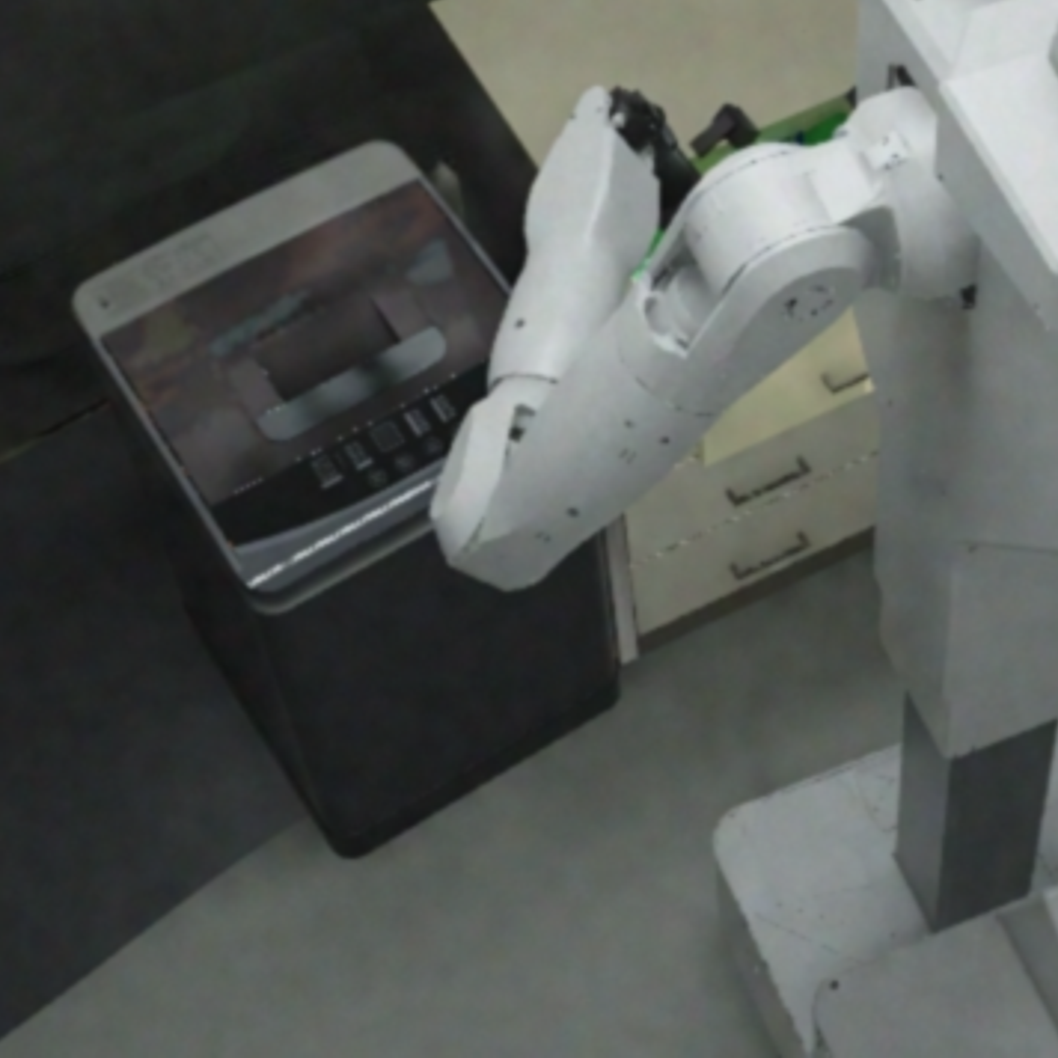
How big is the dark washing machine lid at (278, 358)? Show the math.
Real size ≈ 41.1 cm
Edge pixels: (154, 423), (475, 257)
Apparent size = √((475 - 154)² + (423 - 257)²) = 361 px
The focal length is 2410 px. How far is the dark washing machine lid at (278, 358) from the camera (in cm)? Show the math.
Distance from the camera = focal length · real size / apparent size = 2410 · 41.1 / 361 = 274.4 cm
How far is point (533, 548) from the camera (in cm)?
194.8
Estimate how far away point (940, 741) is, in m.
2.319
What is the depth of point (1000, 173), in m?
1.519
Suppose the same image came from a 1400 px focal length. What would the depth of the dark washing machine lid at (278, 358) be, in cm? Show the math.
Distance from the camera = focal length · real size / apparent size = 1400 · 41.1 / 361 = 159.4 cm
